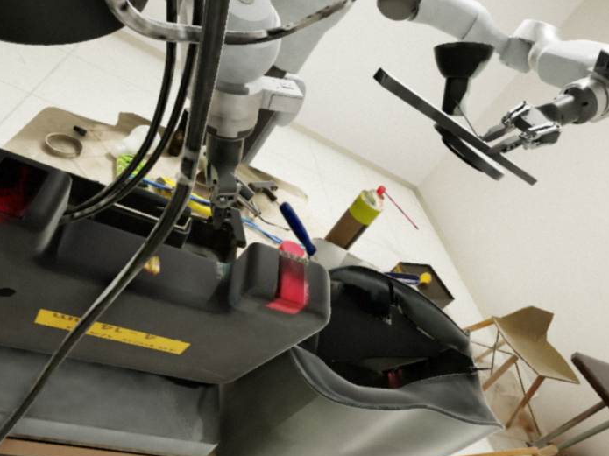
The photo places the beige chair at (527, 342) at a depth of 191.7 cm.
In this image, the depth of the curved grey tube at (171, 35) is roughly 19.6 cm.
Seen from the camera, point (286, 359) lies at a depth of 39.7 cm.
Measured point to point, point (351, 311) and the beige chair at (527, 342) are 181.6 cm apart.
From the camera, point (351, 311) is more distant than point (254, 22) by 12.6 cm.
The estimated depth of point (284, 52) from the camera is 90.5 cm.
